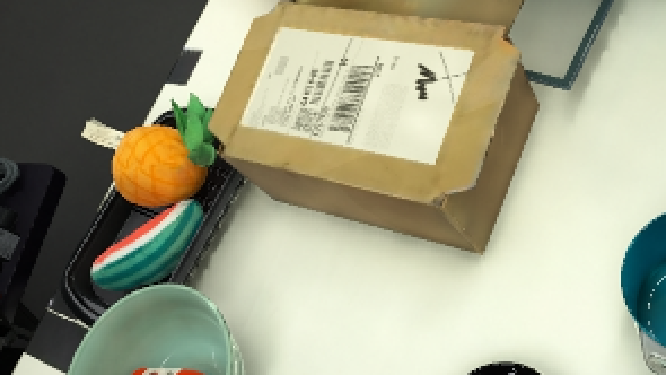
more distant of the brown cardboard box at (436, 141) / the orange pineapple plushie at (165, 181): orange pineapple plushie
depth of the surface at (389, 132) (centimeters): 63.4
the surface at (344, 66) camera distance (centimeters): 68.2
